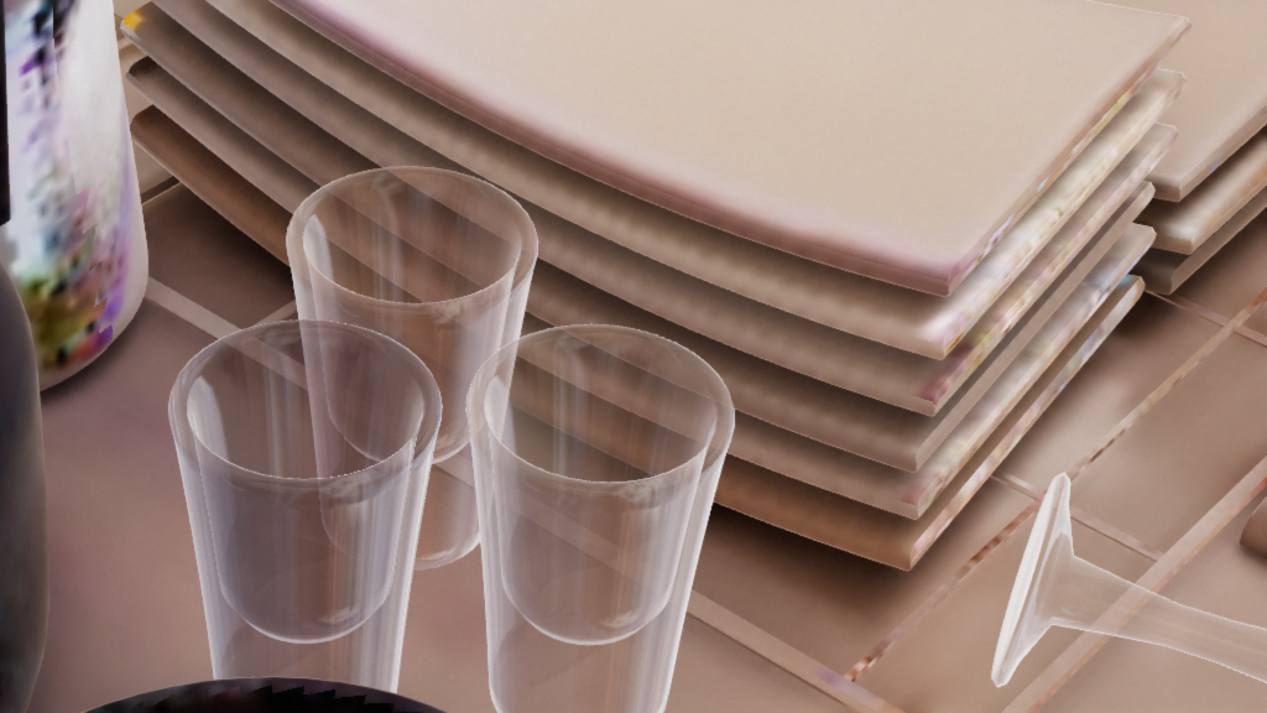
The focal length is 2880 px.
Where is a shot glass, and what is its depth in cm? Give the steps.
Pixel: (334, 519)
Edges: (184, 493), (423, 511)
Apparent size = √((423 - 184)² + (511 - 493)²) = 240 px
Actual size ≈ 3.0 cm
Distance from the camera = focal length × actual size / apparent size = 2880 × 3.0 / 240 = 36.0 cm
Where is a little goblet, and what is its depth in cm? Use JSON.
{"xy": [1117, 610], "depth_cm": 38.9}
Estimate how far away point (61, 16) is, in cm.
40.2
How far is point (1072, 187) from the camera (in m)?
0.41
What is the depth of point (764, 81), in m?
0.42
